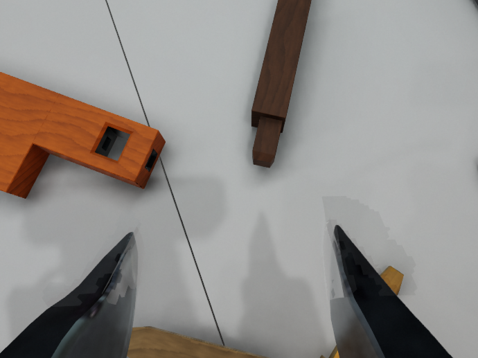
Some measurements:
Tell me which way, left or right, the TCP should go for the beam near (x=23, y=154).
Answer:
Left
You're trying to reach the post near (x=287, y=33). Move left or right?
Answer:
Right
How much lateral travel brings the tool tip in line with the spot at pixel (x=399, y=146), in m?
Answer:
0.072 m to the right
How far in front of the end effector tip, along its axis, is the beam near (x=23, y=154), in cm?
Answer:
6.5 cm
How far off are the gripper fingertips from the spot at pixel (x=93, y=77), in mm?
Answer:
132 mm
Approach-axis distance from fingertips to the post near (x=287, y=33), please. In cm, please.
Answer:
10.9 cm
